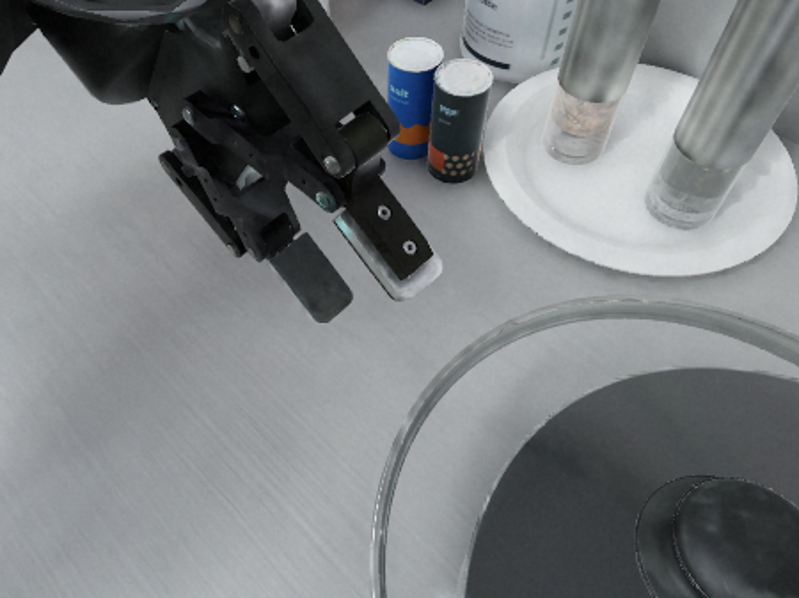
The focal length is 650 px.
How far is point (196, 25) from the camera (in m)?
0.207
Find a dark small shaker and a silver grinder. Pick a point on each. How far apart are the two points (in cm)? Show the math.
Dark small shaker: at (446, 132), depth ≈ 47.8 cm
Silver grinder: at (684, 203), depth ≈ 45.5 cm
Gap in the image plane ≈ 17.1 cm
Depth gap = 47.8 − 45.5 = 2.3 cm
Total distance = √(gap in the image plane² + depth gap²) = √(17.1² + 2.3²) = 17.3 cm
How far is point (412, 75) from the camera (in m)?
0.468
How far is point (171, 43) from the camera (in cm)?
22.0
